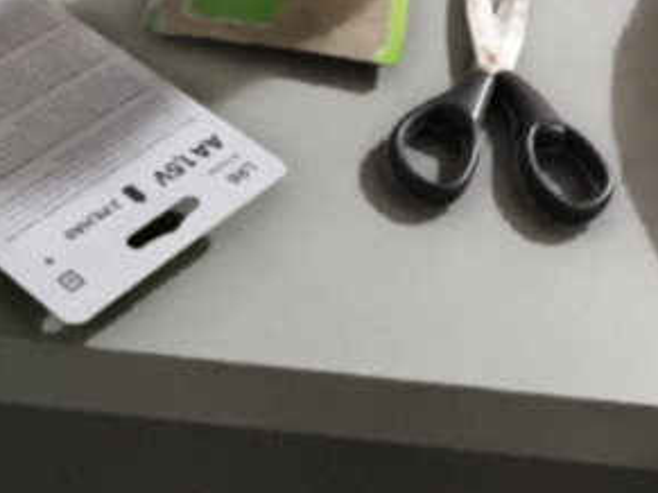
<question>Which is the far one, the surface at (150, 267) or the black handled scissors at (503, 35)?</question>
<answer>the black handled scissors at (503, 35)</answer>
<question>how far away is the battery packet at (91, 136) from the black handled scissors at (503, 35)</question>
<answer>approx. 154 mm</answer>
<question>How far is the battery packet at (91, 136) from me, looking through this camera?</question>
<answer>approx. 337 mm</answer>
